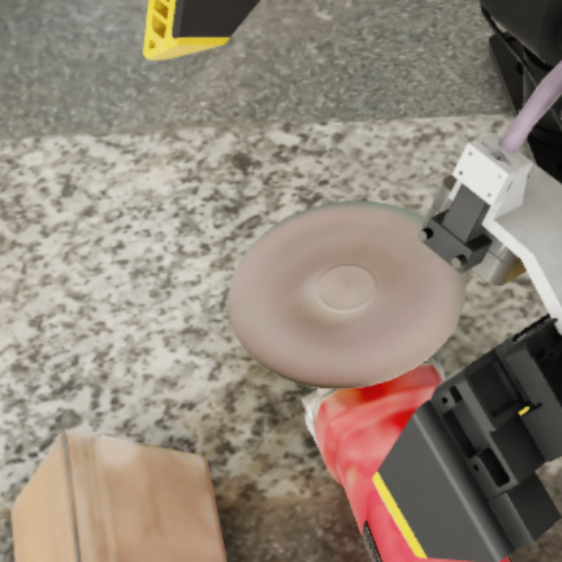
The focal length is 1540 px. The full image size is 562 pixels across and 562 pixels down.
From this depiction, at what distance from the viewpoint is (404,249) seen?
2.771ft

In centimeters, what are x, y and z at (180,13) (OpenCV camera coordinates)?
(-4.8, -12.8, 73.2)

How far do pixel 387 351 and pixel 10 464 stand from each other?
24.7 centimetres

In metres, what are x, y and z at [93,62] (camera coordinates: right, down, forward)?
(-0.141, -0.165, 1.164)

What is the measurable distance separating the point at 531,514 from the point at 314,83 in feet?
2.07

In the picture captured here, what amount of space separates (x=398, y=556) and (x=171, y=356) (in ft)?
0.79

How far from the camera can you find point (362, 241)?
2.797 ft

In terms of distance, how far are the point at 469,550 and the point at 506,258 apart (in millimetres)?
108

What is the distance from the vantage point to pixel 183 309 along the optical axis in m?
0.98

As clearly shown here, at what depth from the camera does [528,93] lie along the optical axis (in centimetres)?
102.2

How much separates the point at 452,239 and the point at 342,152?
50.7 centimetres

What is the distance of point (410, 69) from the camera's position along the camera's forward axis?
112.3cm

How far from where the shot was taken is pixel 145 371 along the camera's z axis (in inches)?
37.32

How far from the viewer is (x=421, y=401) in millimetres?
819

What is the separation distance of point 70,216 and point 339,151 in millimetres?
189

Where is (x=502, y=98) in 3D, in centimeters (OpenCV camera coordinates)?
(15.8, -13.1, 109.0)

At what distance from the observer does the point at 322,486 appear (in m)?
0.88

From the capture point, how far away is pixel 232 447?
2.957ft
